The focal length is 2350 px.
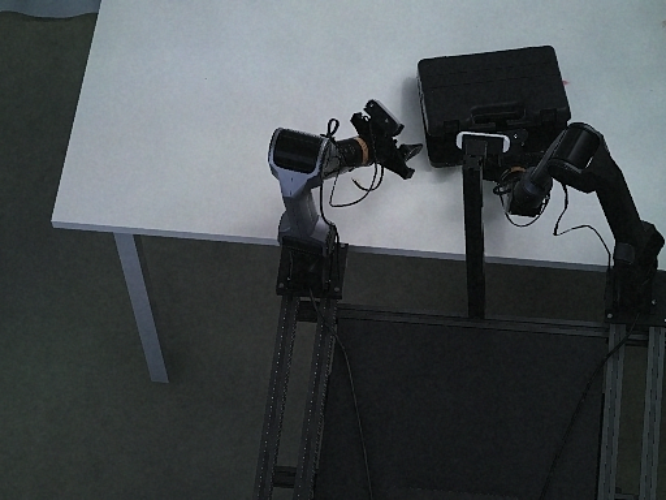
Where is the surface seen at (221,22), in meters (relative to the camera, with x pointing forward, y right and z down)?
(4.675, -0.222, -0.453)

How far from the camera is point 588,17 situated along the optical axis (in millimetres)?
4639

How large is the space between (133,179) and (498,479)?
928mm

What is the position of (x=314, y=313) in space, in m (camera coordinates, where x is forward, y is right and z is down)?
(4.386, -0.035, 0.118)

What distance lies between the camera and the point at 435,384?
4.29m

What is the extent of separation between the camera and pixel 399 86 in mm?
4580

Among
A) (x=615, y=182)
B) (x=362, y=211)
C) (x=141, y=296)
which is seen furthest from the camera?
(x=141, y=296)

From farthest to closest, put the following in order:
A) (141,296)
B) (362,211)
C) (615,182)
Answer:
(141,296) > (362,211) > (615,182)

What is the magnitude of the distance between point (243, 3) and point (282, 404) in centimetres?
88.9

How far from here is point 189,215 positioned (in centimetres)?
445.8

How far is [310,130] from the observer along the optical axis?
4.54 meters

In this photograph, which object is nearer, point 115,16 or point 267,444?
point 267,444

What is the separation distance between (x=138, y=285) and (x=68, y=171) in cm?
33.6

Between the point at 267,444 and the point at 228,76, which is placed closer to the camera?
the point at 267,444

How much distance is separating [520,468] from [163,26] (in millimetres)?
1177

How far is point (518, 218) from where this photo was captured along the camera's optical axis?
442.1cm

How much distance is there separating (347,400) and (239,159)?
21.44 inches

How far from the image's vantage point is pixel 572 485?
4171 mm

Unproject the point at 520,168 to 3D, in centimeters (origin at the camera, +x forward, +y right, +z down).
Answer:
(431.1, 34.6, -14.9)

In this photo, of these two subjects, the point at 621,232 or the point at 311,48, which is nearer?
the point at 621,232

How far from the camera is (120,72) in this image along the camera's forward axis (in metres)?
4.63

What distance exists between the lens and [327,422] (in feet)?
13.99

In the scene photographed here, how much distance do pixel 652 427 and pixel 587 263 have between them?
35.3 centimetres
